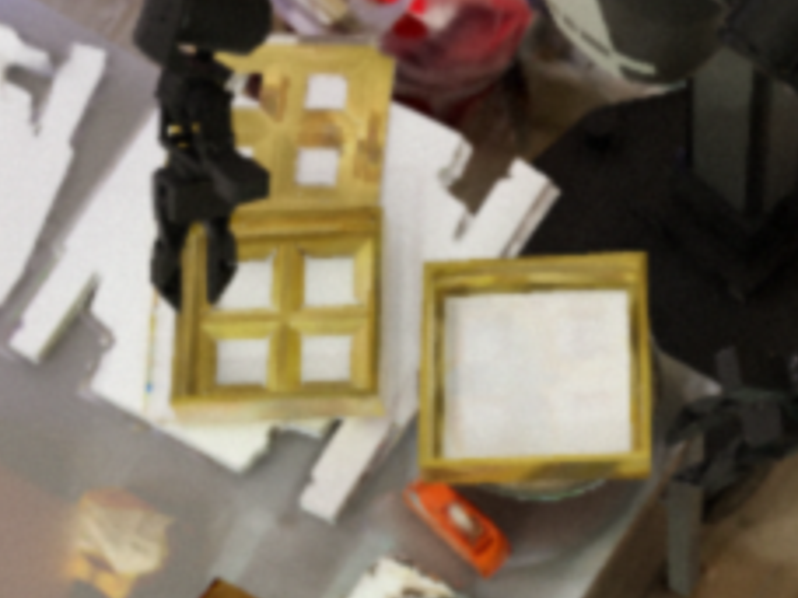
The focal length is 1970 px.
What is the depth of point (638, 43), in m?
2.160
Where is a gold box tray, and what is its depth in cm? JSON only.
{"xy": [530, 400], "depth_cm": 229.6}
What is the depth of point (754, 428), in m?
1.983
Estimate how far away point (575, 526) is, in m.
2.358
